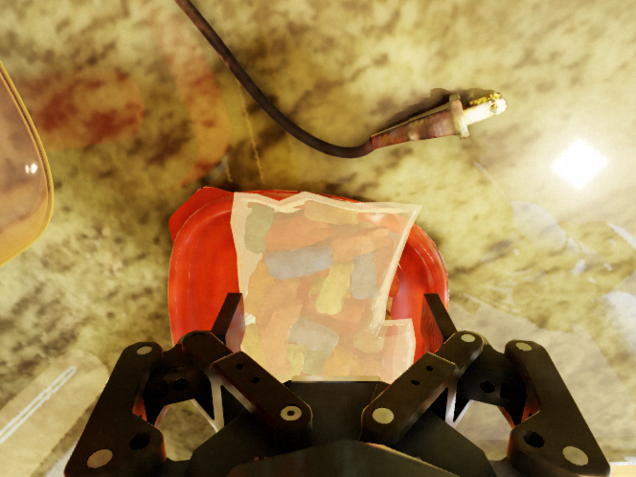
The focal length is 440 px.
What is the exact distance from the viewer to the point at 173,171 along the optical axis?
9.50 inches

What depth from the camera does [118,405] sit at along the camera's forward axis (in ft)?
0.439

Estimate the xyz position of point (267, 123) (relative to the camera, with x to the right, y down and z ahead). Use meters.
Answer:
(-0.025, -0.058, 0.222)

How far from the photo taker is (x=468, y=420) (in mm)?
267

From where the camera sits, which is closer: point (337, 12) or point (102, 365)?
point (337, 12)

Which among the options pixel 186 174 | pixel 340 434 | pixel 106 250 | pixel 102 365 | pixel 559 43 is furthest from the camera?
pixel 102 365

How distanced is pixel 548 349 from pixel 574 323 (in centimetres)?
2.0

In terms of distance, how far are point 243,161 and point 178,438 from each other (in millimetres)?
208

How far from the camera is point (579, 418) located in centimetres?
12.7

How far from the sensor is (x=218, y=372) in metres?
0.142

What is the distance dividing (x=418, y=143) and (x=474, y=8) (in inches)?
2.42

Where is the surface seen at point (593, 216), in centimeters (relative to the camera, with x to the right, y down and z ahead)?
(13.3, -1.0, 21.1)

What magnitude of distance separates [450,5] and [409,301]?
145 mm

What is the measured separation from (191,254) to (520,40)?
7.71 inches

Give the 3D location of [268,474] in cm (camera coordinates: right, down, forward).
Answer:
(-1.0, 4.7, 8.9)

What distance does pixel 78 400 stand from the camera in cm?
31.9

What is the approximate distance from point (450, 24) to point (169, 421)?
0.980 feet

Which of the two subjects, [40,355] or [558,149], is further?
[40,355]

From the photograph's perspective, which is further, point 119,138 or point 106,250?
point 106,250

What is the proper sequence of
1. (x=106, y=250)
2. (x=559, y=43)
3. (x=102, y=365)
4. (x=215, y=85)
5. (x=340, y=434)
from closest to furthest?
(x=340, y=434) → (x=559, y=43) → (x=215, y=85) → (x=106, y=250) → (x=102, y=365)

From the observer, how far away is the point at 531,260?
22.4 cm

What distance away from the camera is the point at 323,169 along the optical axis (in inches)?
8.90

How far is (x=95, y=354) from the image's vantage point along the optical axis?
11.81 inches
